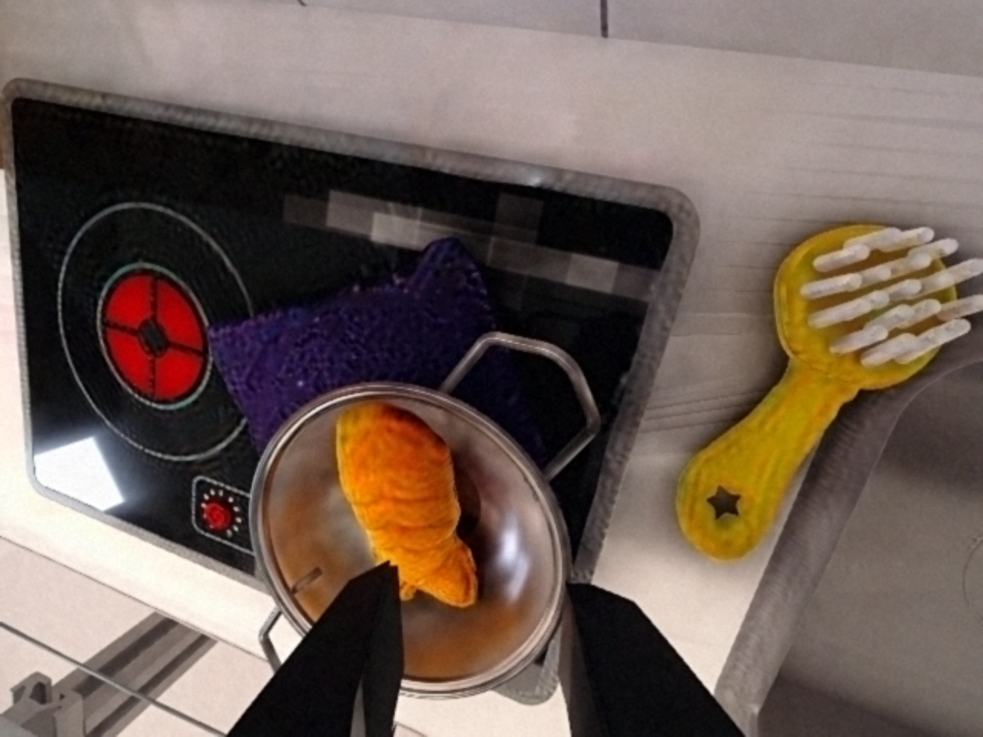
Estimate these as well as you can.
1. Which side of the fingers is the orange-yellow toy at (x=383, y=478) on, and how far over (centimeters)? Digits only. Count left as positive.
2.6
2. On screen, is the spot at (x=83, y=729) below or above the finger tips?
below
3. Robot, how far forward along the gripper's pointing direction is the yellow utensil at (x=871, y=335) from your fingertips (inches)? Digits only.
1.1
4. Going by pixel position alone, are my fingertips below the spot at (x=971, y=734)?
no
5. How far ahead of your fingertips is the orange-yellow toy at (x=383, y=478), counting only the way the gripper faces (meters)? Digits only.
0.031
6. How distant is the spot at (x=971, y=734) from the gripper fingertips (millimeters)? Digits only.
242
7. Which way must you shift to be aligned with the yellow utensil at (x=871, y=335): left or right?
right
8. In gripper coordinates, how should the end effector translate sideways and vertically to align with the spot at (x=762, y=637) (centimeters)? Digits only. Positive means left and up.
-8.6, -5.2
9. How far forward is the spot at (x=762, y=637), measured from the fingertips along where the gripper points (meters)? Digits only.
0.046
